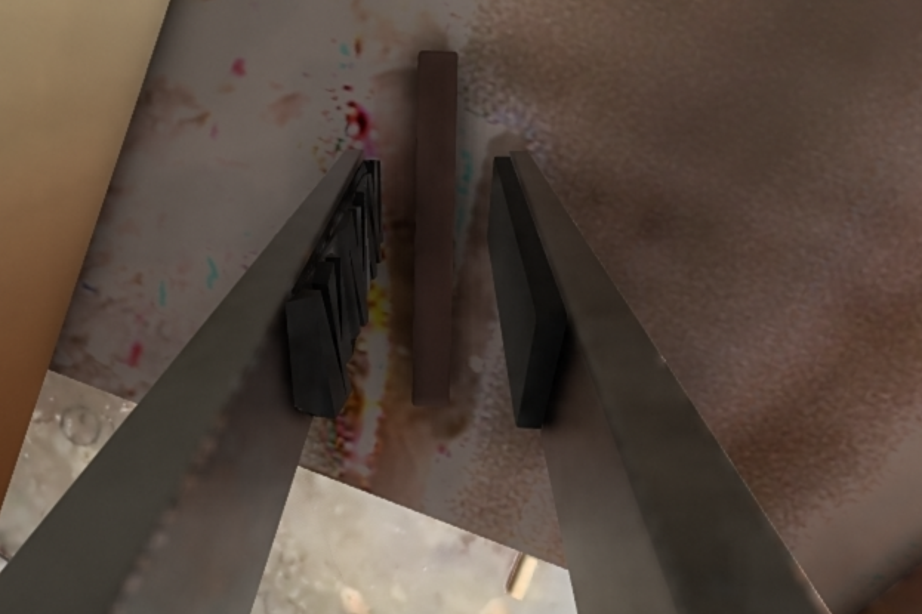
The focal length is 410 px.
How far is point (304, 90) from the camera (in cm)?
10.2
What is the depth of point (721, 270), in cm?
10.2
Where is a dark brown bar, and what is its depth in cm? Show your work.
Position in the image: (443, 80)
Edges: (431, 406), (438, 50)
Apparent size = sqrt((438 - 431)**2 + (406 - 50)**2) = 356 px
True size ~ 8.2 cm
Distance from the camera = focal length * true size / apparent size = 410 * 8.2 / 356 = 9.4 cm
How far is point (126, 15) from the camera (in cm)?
9.1
